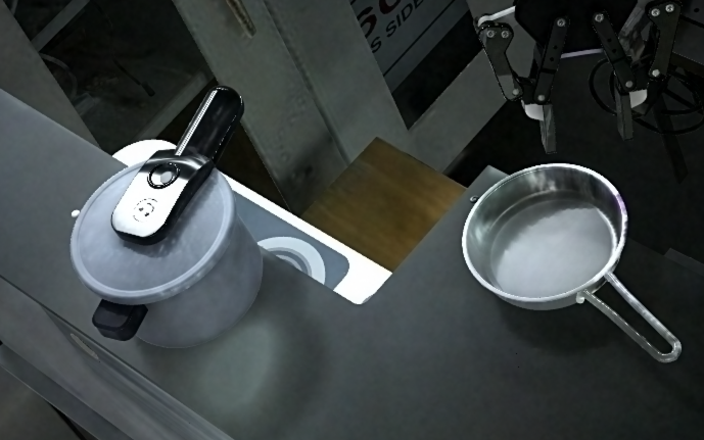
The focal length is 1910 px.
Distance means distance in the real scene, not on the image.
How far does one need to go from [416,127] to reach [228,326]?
1.556 meters

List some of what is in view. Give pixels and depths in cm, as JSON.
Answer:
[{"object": "silver frying pan", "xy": [517, 236], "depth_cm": 141.0}]

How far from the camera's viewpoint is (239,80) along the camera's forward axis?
8.603 feet

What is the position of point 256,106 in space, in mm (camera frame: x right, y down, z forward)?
(-133, -159, 2671)

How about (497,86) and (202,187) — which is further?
(497,86)

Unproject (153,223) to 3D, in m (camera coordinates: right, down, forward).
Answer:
(-0.144, 0.002, 1.389)

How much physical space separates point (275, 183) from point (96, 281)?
1.379m

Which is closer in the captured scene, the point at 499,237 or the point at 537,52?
the point at 537,52

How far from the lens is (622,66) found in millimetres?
1303

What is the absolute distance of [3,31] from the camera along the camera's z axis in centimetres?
228.3

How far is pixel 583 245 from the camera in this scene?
138.8cm

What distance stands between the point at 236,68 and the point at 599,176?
127.7cm

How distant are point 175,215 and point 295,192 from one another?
4.659 ft

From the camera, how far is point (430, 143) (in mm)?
3006

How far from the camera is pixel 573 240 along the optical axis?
1.393 m

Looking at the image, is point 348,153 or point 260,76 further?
point 348,153

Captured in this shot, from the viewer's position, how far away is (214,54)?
2.564 metres

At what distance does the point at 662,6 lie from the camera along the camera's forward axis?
50.62 inches
